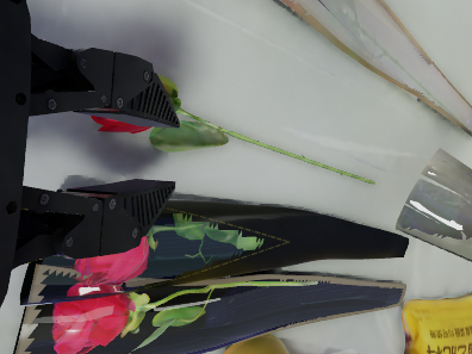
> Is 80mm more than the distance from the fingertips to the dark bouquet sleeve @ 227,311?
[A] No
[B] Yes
A
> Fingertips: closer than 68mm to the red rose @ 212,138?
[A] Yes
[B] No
B
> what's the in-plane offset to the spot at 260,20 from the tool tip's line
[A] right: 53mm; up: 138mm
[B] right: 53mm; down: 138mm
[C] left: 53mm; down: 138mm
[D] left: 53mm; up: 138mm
A
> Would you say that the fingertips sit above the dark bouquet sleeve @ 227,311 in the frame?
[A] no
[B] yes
B
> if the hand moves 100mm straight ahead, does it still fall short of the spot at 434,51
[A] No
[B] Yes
B
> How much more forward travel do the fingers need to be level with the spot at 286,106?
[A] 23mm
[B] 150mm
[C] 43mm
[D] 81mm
B
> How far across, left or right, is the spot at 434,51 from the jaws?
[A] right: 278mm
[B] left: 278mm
A
